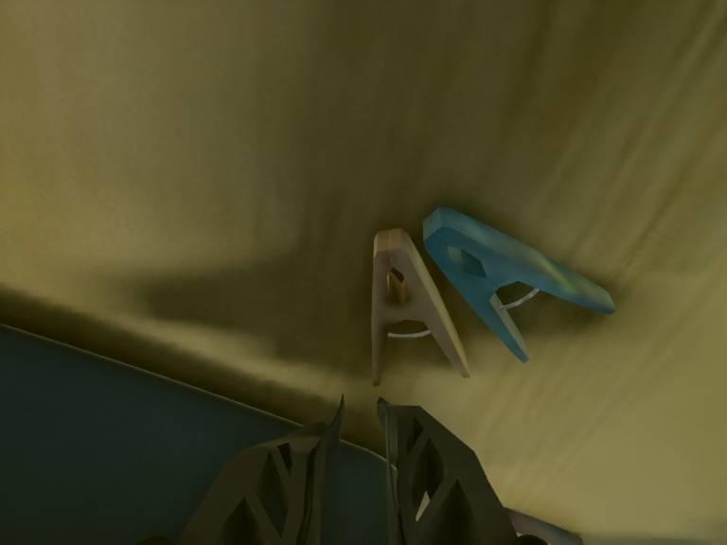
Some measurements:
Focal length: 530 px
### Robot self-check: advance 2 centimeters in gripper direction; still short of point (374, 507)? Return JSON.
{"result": false}

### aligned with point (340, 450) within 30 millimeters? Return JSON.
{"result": false}

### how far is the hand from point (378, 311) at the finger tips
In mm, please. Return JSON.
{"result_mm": 26}

